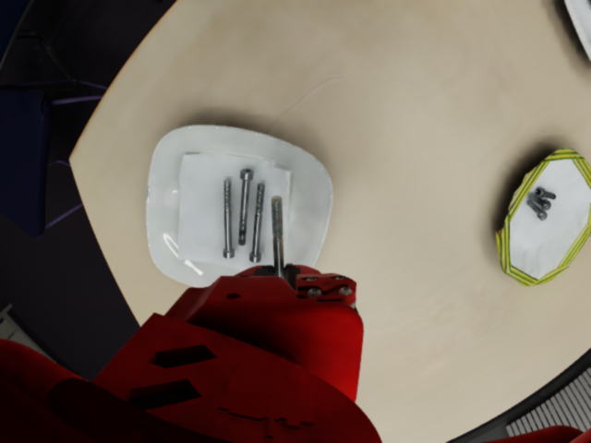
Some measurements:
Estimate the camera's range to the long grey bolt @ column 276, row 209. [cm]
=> 15.2 cm.
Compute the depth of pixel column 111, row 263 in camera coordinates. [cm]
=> 27.8 cm.
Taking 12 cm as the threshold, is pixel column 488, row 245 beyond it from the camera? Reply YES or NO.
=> YES.
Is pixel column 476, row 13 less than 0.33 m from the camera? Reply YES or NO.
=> YES.
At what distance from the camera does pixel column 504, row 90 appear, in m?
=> 0.186 m.
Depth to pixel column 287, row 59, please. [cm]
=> 19.3 cm.
